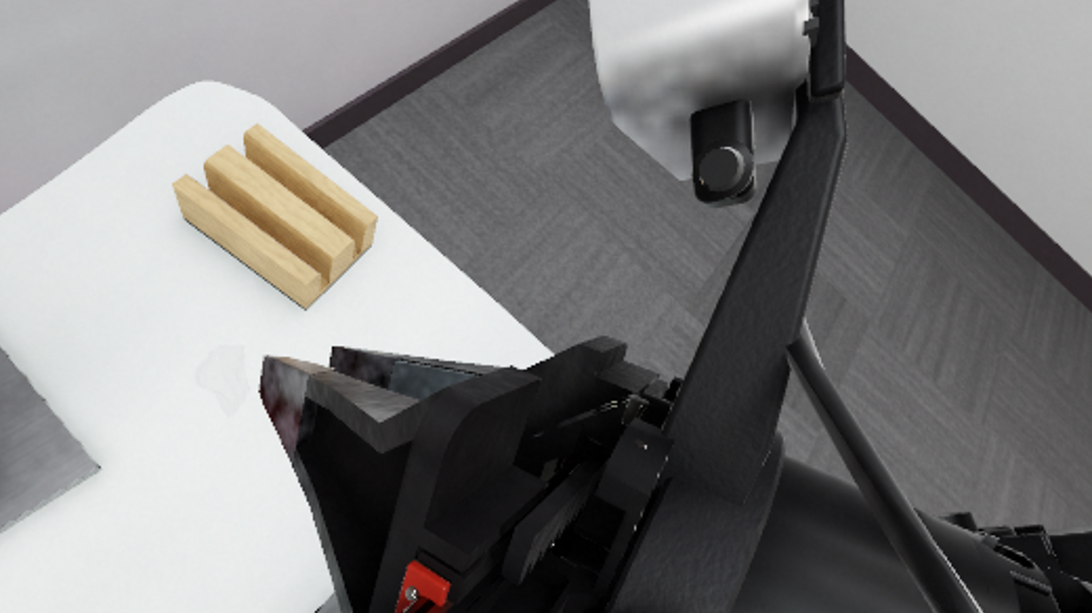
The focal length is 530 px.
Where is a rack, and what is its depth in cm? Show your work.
Location: (322, 238)
Endpoints: (237, 259), (311, 164)
Span in the image = sqrt((311 - 237)^2 + (259 - 164)^2) = 120 px
True span: about 8.9 cm
Depth = focal length * true span / span in the image = 530 * 8.9 / 120 = 39.3 cm
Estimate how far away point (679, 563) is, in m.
0.076
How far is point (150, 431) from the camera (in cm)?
34.1
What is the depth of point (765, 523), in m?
0.077
